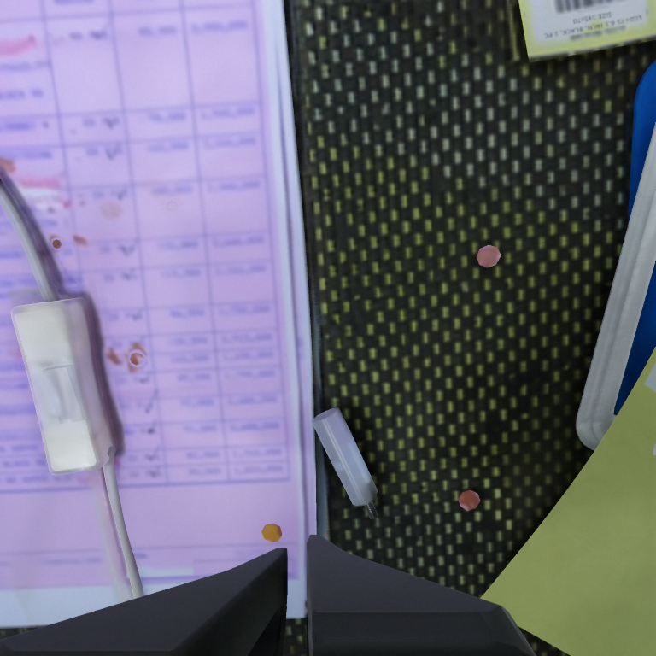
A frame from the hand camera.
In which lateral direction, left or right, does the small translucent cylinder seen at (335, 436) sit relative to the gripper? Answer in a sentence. For the small translucent cylinder seen at (335, 436), it's right.
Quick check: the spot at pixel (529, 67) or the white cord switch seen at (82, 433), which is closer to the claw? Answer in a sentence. The white cord switch seen at (82, 433) is nearer.
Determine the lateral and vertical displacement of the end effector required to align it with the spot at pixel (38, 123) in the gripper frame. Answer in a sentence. To line the gripper up with the spot at pixel (38, 123) in its own frame, it should move 93 mm left and 132 mm up.
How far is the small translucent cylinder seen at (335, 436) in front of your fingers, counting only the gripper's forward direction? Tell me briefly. Around 43 mm forward.
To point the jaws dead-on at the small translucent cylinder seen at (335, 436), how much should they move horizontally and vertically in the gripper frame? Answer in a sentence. To line the gripper up with the small translucent cylinder seen at (335, 436) in its own frame, it should move 10 mm right and 22 mm up.
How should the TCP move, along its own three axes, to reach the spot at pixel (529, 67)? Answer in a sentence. In the gripper's frame, the offset from the fingertips to the spot at pixel (529, 67) is 77 mm right, 151 mm up and 40 mm forward.
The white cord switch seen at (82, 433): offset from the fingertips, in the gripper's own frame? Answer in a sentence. In the end effector's own frame, reaching the white cord switch seen at (82, 433) takes a move of 79 mm left, 24 mm up and 42 mm forward.
